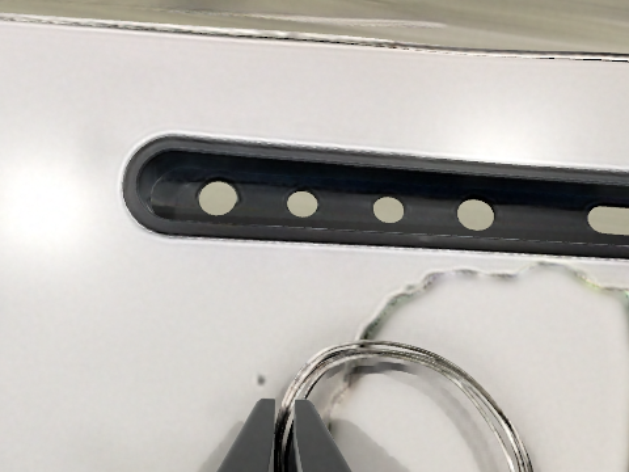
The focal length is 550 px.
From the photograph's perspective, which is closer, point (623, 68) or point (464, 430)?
point (464, 430)

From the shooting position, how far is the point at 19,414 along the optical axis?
11.5 cm

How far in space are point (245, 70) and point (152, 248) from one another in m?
0.050

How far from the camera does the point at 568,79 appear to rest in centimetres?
14.0

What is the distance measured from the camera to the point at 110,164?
5.04 inches

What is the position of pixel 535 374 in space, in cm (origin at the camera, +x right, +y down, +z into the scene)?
(4.8, 3.0, 12.4)

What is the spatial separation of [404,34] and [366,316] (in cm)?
34.9

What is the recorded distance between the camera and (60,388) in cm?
11.6

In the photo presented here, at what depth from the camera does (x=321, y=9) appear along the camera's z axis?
42.3 centimetres

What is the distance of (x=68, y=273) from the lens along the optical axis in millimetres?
122

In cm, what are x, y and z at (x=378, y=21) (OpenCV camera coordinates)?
(4.9, -16.5, 42.3)

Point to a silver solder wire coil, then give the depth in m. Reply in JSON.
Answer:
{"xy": [447, 366], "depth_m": 0.115}

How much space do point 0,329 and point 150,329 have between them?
0.033 meters

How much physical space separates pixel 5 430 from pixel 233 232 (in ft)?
0.210

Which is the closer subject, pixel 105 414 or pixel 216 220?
pixel 105 414

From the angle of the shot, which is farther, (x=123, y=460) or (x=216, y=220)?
(x=216, y=220)

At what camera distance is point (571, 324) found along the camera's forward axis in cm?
12.6

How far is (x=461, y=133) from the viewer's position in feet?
0.443
